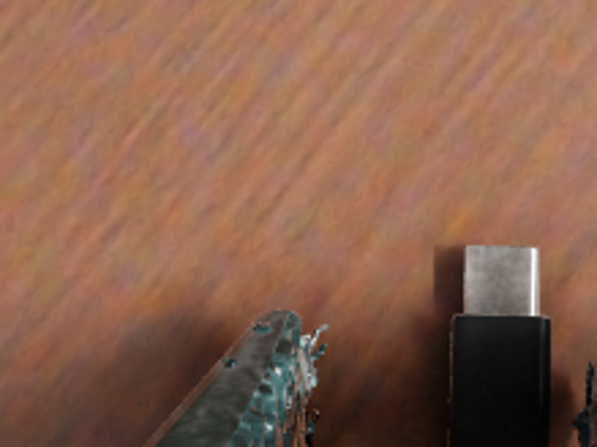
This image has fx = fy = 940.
Between point x=268, y=410 and point x=134, y=115, the one that comes first in depth is point x=268, y=410.
In camera coordinates, point x=55, y=344 has a depth of 114mm.
Along the camera's viewing axis, point x=134, y=328 is 113mm out.
Point x=522, y=1 appears at a camera distance of 109mm.
Point x=467, y=224 sits 108mm from the camera.
From where the picture was taken, point x=369, y=361 is about 108mm away.
